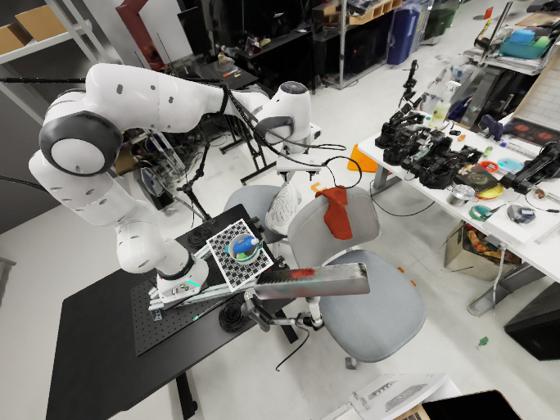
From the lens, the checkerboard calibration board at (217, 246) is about 988 mm away.
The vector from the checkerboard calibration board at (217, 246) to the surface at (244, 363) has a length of 935 mm.
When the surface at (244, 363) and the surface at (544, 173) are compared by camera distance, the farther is the surface at (244, 363).
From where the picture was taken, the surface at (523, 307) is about 1306 mm away.
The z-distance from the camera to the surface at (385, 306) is 1028 mm.
